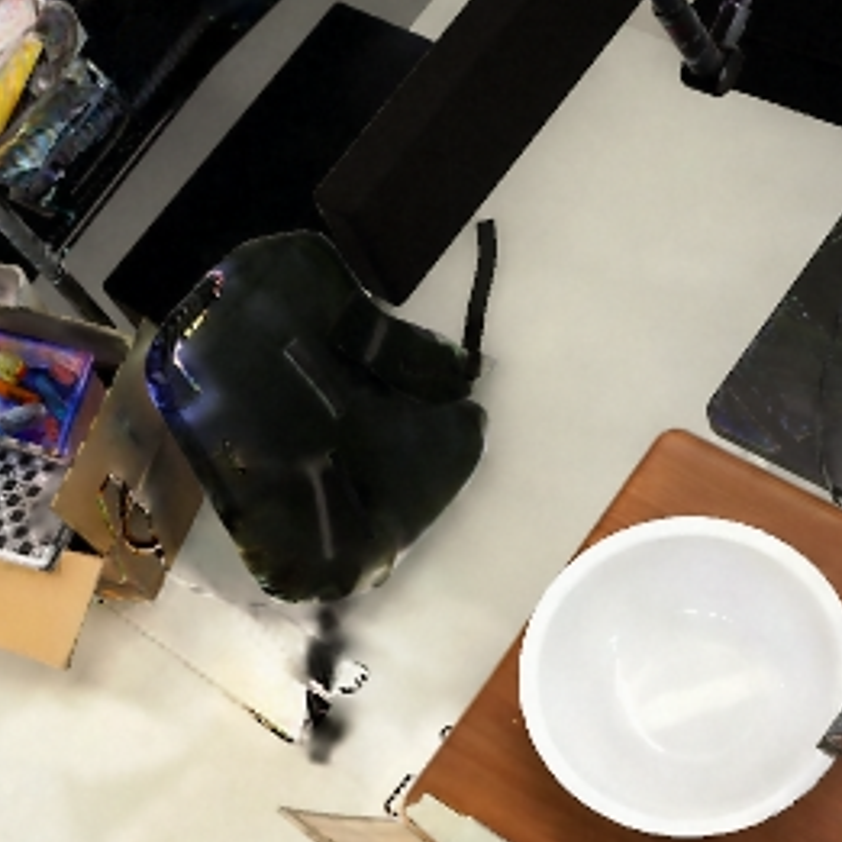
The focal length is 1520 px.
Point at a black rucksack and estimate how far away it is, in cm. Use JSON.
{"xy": [317, 521], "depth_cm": 184.8}
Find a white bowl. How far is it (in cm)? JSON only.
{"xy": [691, 724], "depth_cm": 100.5}
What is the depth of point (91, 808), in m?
1.989
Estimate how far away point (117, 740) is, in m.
2.017
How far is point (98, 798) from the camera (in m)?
1.992
